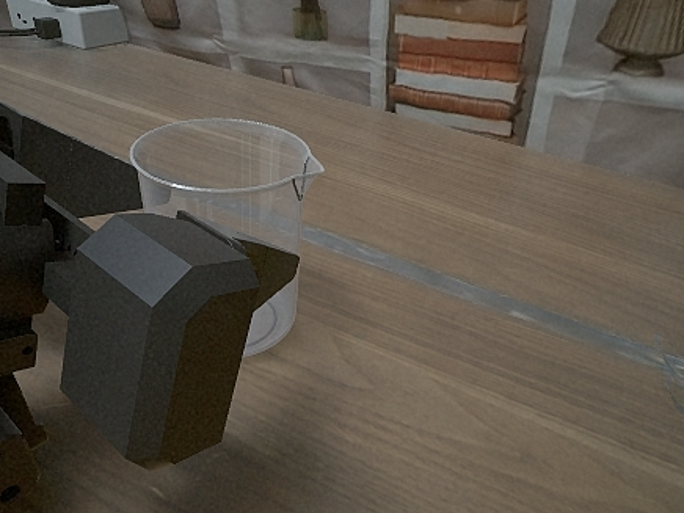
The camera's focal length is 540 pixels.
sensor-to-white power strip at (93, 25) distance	0.67 m
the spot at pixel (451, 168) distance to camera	0.47 m
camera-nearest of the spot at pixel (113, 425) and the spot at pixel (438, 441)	The spot at pixel (113, 425)
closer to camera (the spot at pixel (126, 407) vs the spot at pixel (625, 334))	The spot at pixel (126, 407)
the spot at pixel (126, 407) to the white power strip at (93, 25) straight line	0.67 m
